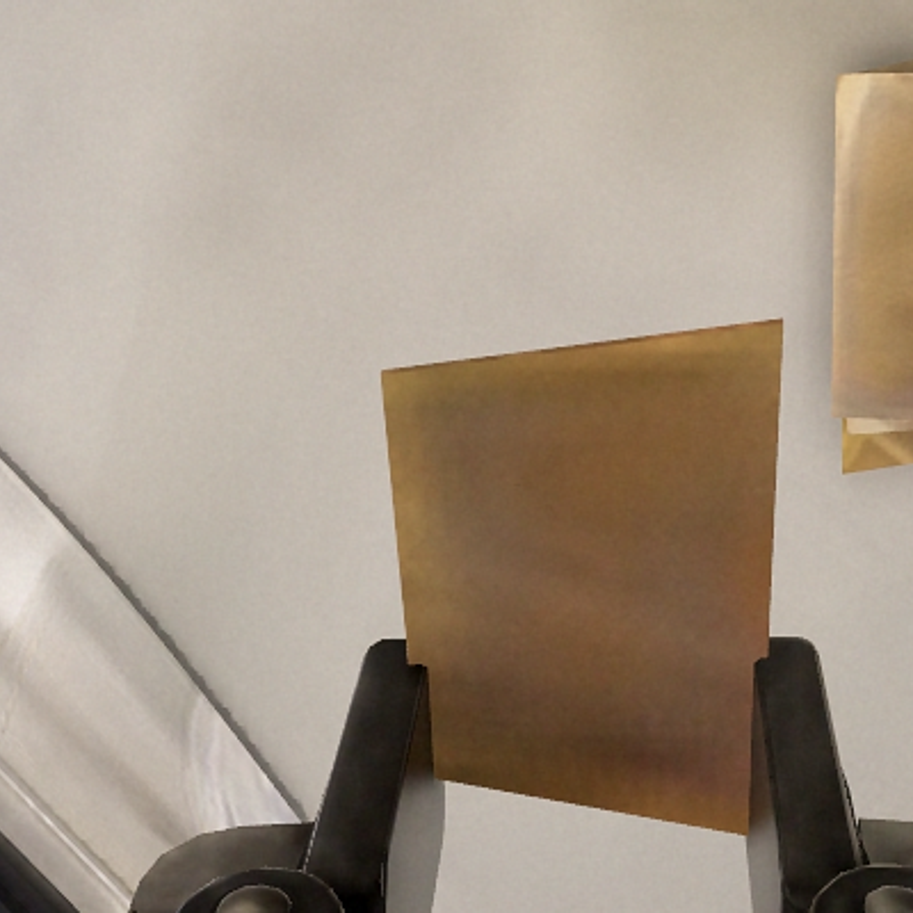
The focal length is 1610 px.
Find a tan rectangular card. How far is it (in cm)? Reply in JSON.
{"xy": [567, 503], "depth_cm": 13.7}
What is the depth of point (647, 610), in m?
0.141
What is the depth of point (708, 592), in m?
0.140
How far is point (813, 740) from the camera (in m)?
0.131
